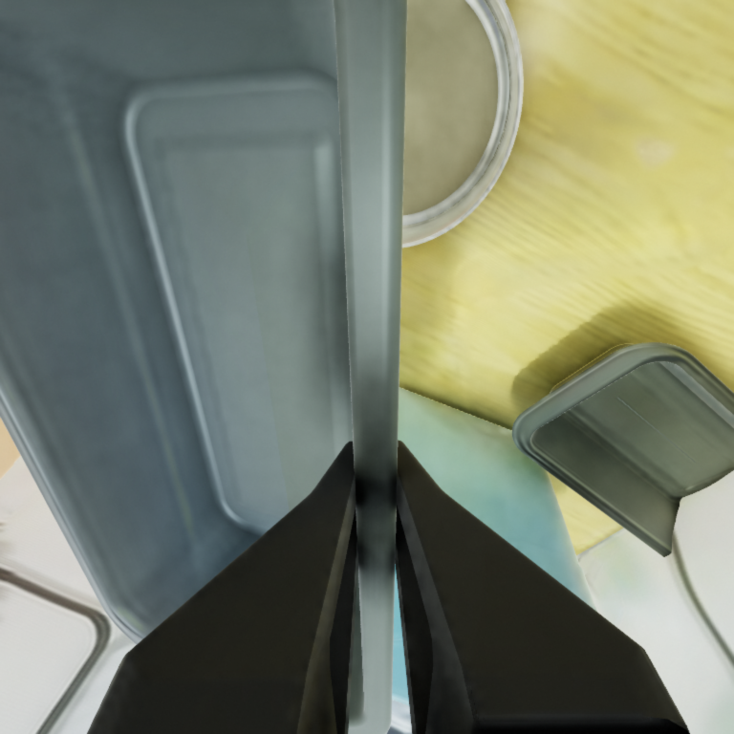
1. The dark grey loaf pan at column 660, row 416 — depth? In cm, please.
34.4 centimeters.
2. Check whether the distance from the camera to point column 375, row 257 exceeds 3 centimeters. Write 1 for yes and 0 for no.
1
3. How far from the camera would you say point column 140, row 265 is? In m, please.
0.146 meters.
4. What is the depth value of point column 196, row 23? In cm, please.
8.8 centimeters.
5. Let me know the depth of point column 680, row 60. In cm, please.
21.8 centimeters.
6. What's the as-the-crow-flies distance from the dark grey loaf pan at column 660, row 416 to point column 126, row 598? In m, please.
0.392 meters.
